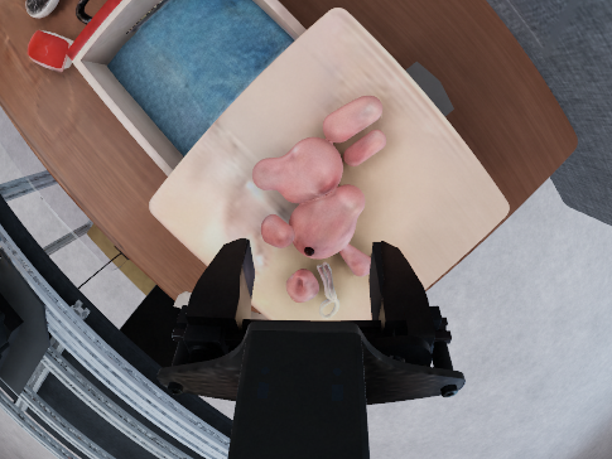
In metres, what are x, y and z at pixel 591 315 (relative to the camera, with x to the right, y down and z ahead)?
(1.201, 0.366, 1.104)

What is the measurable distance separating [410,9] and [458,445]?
174.5 centimetres

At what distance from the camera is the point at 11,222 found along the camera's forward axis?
320 millimetres

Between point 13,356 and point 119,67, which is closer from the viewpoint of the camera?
point 119,67

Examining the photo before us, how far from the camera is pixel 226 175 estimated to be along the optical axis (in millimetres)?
183

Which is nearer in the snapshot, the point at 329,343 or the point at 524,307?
the point at 329,343

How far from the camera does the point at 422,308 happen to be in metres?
0.112

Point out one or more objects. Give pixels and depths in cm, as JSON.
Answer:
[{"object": "pink plush toy", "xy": [304, 175], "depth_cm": 15.4}]

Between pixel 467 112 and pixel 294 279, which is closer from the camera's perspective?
pixel 294 279

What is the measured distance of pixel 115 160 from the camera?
0.937ft

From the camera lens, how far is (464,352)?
1.152 meters

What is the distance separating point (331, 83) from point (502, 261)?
1.097 meters

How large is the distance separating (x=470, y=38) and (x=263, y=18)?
6.87 inches

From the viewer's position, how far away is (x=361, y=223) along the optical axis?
0.189 metres

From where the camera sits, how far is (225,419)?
39.4 cm

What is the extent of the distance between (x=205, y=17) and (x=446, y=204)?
0.197 m

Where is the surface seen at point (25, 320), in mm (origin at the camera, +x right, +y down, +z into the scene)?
(-327, 104, 307)

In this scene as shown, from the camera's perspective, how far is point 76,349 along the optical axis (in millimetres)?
320
